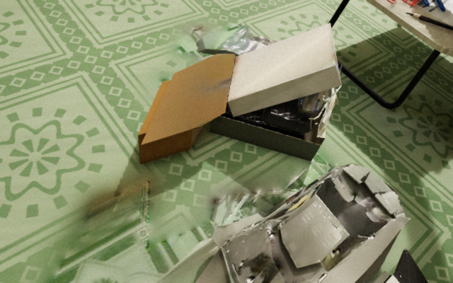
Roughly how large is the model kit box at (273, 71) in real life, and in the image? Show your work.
True size ≈ 21.6 cm
Endpoints: (230, 84), (336, 54)
Apparent size = √((336 - 230)² + (84 - 54)²) = 110 px
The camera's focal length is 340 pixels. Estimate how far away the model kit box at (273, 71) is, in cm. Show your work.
Distance = focal length · true size / apparent size = 340 · 21.6 / 110 = 66.8 cm
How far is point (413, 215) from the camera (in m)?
0.711
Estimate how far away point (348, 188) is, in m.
0.644
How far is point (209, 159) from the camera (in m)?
0.712
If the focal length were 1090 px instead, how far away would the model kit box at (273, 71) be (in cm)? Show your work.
Distance = focal length · true size / apparent size = 1090 · 21.6 / 110 = 214.0 cm
